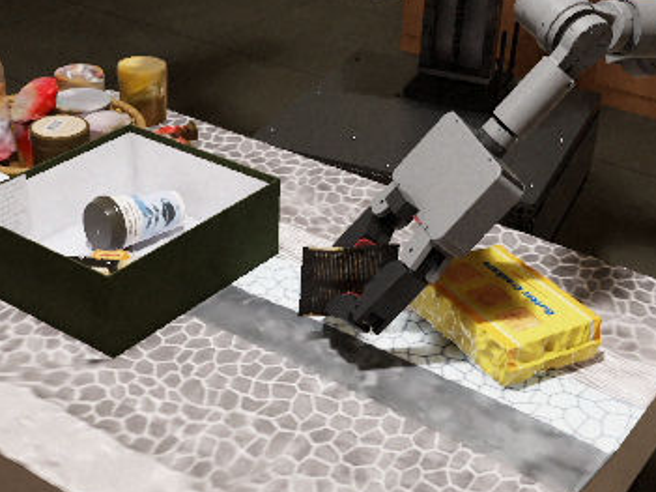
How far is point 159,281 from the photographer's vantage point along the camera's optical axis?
4.616ft

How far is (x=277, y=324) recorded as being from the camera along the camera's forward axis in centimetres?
146.2

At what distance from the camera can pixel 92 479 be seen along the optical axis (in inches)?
46.88

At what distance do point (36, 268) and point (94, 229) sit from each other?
0.605 feet

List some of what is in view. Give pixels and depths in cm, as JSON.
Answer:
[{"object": "yellow cracker pack", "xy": [486, 318], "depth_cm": 138.6}, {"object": "dark green box", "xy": [184, 270], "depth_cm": 144.2}]

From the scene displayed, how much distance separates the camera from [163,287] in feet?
4.65

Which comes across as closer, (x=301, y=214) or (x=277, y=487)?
(x=277, y=487)

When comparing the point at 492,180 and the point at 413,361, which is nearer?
the point at 492,180

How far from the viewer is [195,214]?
5.535 ft

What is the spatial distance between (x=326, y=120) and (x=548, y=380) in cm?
83.8

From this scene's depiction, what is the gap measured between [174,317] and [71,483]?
32.5 centimetres

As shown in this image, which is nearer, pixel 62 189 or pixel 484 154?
pixel 484 154

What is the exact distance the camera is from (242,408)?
1307 mm

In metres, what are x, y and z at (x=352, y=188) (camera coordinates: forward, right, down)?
(1.807, 0.039, -0.092)

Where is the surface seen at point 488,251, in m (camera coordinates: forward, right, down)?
(1.528, 0.215, 0.008)

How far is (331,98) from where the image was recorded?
216.3 centimetres

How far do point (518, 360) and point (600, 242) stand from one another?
1.29m

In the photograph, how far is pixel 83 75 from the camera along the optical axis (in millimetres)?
1957
